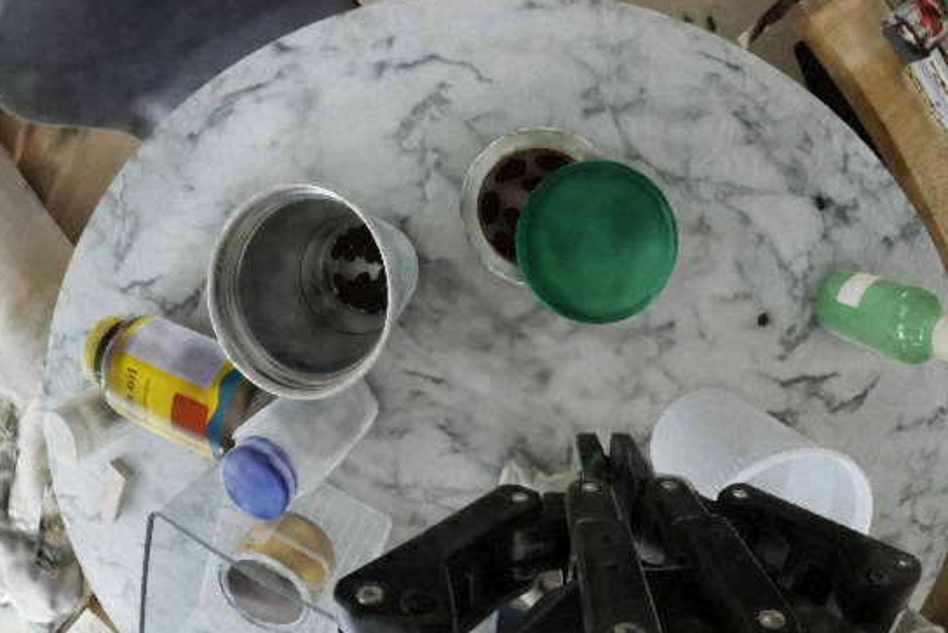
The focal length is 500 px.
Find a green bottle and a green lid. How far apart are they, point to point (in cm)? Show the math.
Green bottle: pixel (870, 318), depth: about 24.5 cm
Green lid: pixel (607, 246), depth: about 24.6 cm
Gap in the image plane: about 17.3 cm
Depth gap = 24.6 - 24.5 = 0.1 cm
Total distance = sqrt(gap in the image plane^2 + depth gap^2) = sqrt(17.3^2 + 0.1^2) = 17.3 cm
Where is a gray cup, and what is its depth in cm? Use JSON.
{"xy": [274, 328], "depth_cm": 24.8}
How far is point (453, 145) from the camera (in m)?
0.296
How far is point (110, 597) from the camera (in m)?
0.445
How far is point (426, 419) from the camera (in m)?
0.351
